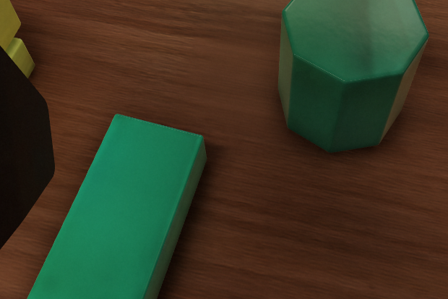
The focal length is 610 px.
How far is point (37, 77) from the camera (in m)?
0.206
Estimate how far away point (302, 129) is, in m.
0.189
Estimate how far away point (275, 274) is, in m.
0.170
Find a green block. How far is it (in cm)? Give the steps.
Pixel: (361, 35)
Edges: (280, 36), (410, 85)
Apparent size = √((410 − 280)² + (85 − 36)²) = 139 px
True size ≈ 4.0 cm
Distance from the camera = focal length × true size ÷ apparent size = 610 × 4.0 ÷ 139 = 17.6 cm
